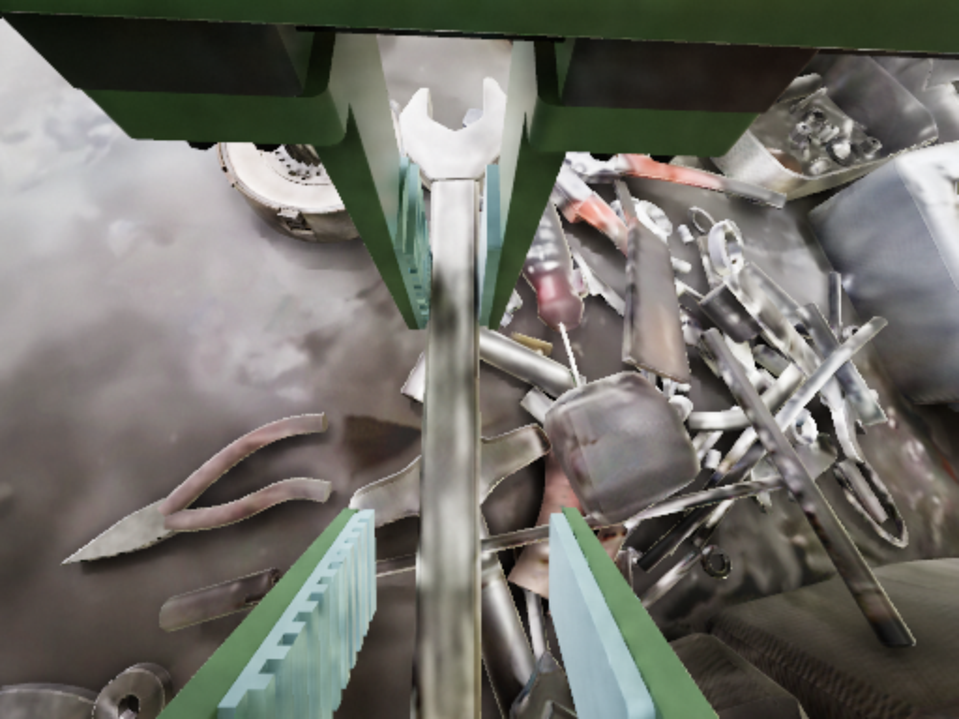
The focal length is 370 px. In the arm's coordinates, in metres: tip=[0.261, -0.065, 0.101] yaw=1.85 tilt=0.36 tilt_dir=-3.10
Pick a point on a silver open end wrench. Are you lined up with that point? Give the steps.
Silver open end wrench: at (456, 572)
Where the gripper would land: (459, 551)
Offset right in the image ~ 0.000 m
Offset up in the image ~ -0.005 m
Image right, in the arm's axes = (cos(yaw), sin(yaw)) = (cos(1.85), sin(1.85)) = (-0.276, 0.961)
Image up, in the arm's axes = (-sin(yaw), cos(yaw)) = (-0.961, -0.276)
Move = offset right * image right + offset up * image up = 0.000 * (-0.276, 0.961) + (-0.005) * (-0.961, -0.276) = (0.005, 0.001) m
Goal = tip + move = (0.261, -0.065) + (0.005, 0.001) = (0.266, -0.064) m
Distance to move = sqrt(0.005**2 + 0.001**2) = 0.005 m
Lined up (within 0.02 m)? 0.005 < 0.02, so yes
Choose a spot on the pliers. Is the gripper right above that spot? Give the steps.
Pliers: at (169, 512)
Where the gripper would land: (459, 551)
Offset right in the image ~ -0.152 m
Offset up in the image ~ -0.003 m
Image right, in the arm's axes = (cos(yaw), sin(yaw)) = (cos(1.85), sin(1.85)) = (-0.276, 0.961)
Image up, in the arm's axes = (-sin(yaw), cos(yaw)) = (-0.961, -0.276)
Move = offset right * image right + offset up * image up = -0.152 * (-0.276, 0.961) + (-0.003) * (-0.961, -0.276) = (0.045, -0.145) m
Goal = tip + move = (0.261, -0.065) + (0.045, -0.145) = (0.306, -0.210) m
Distance to move = sqrt(0.045**2 + (-0.145)**2) = 0.152 m
Lined up (within 0.02 m)? 0.152 >= 0.02, so no
